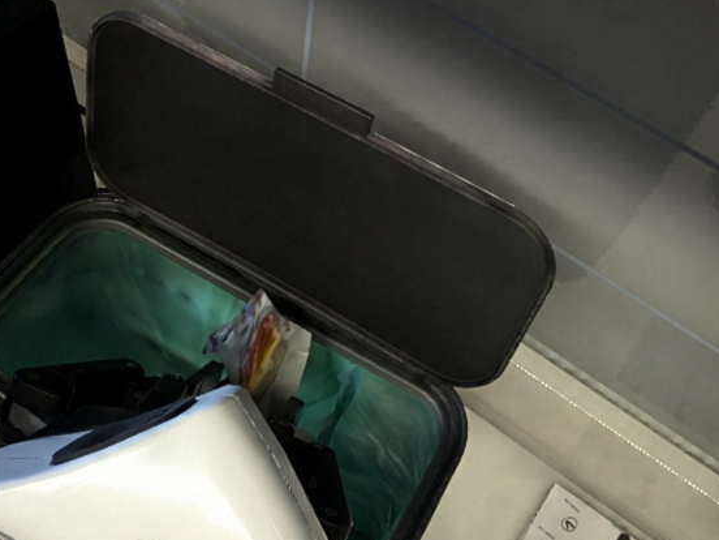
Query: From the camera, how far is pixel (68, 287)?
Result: about 46.1 cm
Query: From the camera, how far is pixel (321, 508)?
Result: about 28.8 cm
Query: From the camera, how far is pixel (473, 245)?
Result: about 34.3 cm
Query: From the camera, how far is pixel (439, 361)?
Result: about 39.2 cm
